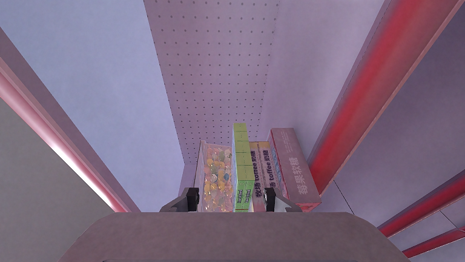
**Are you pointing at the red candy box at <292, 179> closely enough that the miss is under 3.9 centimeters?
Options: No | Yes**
No

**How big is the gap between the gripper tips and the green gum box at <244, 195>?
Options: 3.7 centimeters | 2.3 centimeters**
3.7 centimeters

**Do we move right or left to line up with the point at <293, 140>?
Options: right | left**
right

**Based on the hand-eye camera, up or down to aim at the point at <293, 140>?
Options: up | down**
up

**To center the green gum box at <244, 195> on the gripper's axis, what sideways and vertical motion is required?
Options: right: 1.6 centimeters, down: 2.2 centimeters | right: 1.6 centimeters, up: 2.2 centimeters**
right: 1.6 centimeters, down: 2.2 centimeters

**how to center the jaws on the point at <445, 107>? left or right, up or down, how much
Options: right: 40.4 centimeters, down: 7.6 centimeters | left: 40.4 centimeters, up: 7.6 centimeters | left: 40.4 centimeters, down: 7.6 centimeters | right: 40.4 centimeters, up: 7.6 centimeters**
right: 40.4 centimeters, up: 7.6 centimeters

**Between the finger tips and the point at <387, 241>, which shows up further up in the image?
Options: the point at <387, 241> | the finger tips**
the finger tips

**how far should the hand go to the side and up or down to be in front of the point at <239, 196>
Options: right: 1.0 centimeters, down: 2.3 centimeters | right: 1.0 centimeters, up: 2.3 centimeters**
right: 1.0 centimeters, down: 2.3 centimeters

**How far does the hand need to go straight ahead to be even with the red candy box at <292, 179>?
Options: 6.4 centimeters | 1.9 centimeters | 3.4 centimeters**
3.4 centimeters

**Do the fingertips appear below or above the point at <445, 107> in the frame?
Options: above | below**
below

